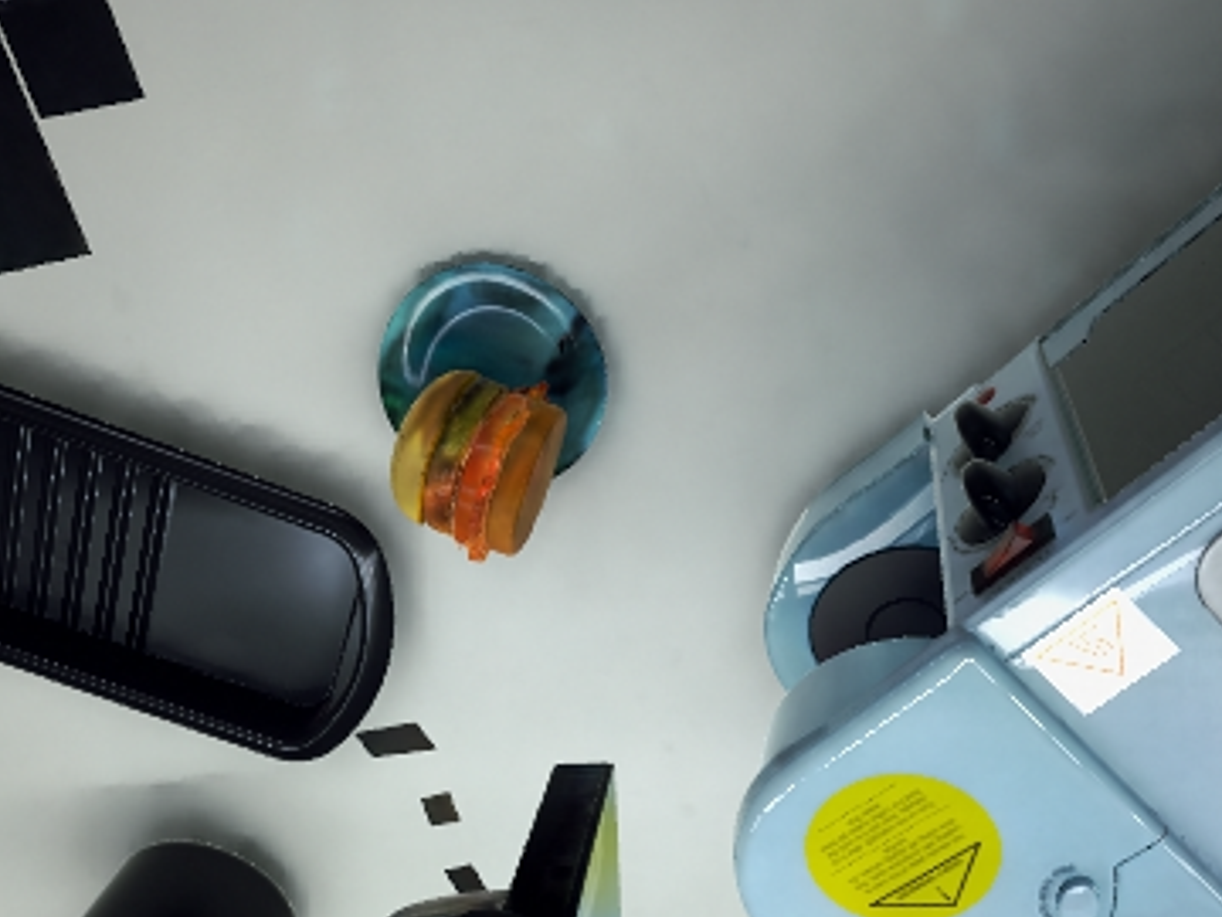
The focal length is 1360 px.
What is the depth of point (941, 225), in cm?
55.6
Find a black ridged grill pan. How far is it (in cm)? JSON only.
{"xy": [96, 541], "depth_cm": 67.3}
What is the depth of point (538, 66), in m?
0.543
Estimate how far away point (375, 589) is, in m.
0.635
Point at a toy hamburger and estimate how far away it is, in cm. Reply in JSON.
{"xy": [480, 443], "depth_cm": 54.9}
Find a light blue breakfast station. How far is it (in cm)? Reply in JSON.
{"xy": [1037, 680], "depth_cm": 42.1}
